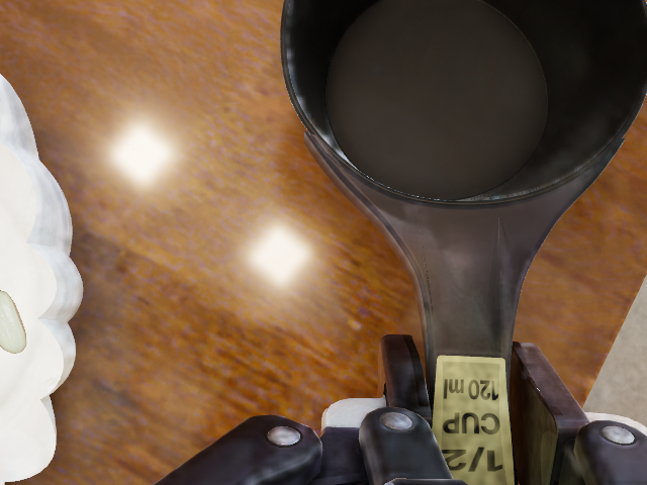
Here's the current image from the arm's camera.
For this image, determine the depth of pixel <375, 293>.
roughly 0.222 m
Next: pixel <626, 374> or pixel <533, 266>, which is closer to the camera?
pixel <533, 266>
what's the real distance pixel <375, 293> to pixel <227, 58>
roughly 0.084 m
